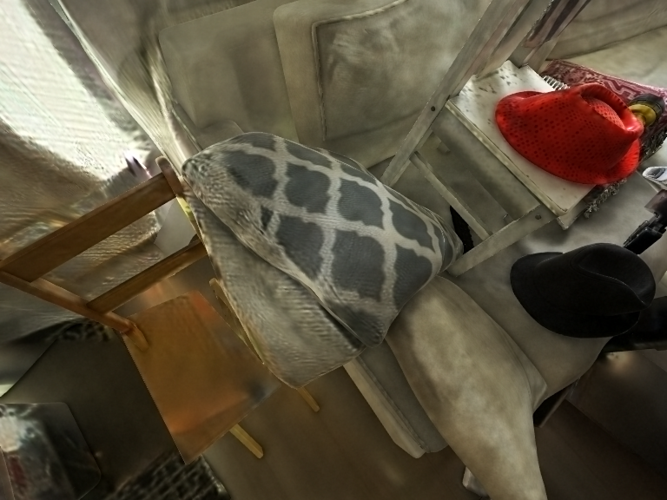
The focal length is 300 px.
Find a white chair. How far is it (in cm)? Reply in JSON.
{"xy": [457, 126], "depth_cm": 51.8}
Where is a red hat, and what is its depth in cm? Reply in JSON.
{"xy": [587, 128], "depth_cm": 45.7}
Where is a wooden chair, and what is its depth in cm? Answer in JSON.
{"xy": [164, 340], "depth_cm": 67.9}
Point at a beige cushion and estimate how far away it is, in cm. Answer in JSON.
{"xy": [472, 402], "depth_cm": 38.3}
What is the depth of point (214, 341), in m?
0.69
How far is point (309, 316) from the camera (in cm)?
43.5
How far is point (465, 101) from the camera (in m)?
0.52
